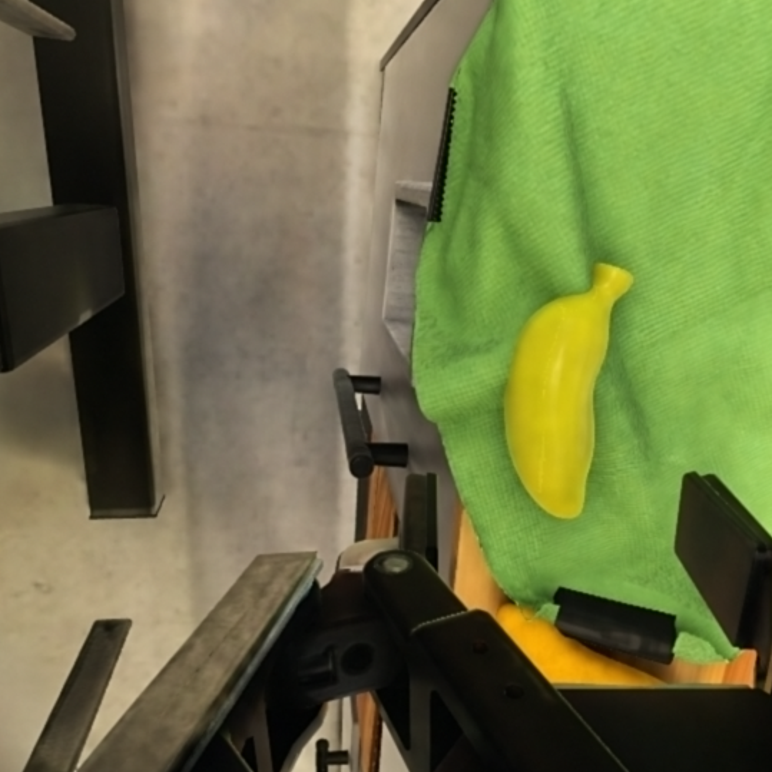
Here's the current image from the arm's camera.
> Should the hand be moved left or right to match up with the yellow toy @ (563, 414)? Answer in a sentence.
Aligning the TCP with the yellow toy @ (563, 414) requires a shift to the right.
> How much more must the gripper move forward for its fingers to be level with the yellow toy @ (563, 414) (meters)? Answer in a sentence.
Along the tool axis, the yellow toy @ (563, 414) sits beyond the tool tip by 0.071m.
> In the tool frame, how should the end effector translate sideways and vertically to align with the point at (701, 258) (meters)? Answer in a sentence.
The alignment correction needed for the point at (701, 258) in the gripper's frame is 0.070m right and 0.042m up.
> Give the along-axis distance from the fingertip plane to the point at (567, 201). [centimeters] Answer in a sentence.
The along-axis distance from the fingertips to the point at (567, 201) works out to 9.3cm.
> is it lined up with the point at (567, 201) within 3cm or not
No
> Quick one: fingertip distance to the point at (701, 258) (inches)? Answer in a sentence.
The distance separating the point at (701, 258) from the fingertips is 5.5in.
